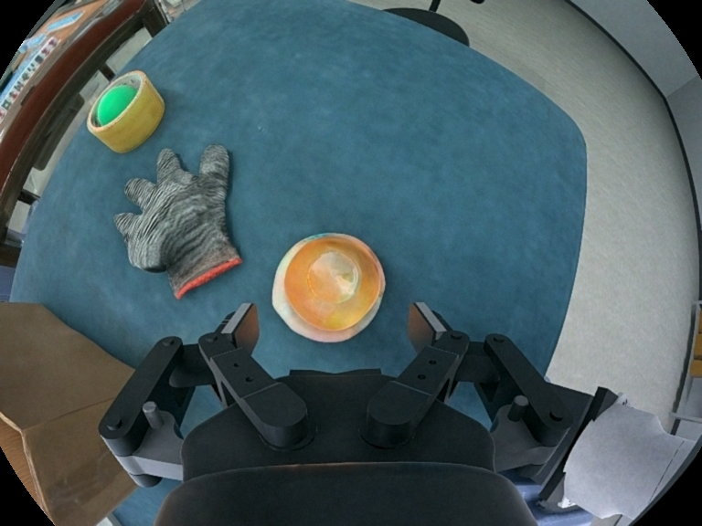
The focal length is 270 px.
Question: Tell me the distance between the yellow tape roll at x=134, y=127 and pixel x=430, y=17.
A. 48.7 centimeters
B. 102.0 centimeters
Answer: B. 102.0 centimeters

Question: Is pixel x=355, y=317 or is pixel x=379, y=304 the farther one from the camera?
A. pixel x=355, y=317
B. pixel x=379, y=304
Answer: B. pixel x=379, y=304

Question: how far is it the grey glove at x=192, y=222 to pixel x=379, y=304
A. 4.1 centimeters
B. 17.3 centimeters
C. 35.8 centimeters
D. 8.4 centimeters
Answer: B. 17.3 centimeters

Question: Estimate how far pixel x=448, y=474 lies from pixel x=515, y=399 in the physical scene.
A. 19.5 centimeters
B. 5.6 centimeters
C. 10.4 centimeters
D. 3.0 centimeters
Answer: B. 5.6 centimeters

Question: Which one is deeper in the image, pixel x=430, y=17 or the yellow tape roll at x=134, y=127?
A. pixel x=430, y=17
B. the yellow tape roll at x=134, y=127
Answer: A. pixel x=430, y=17

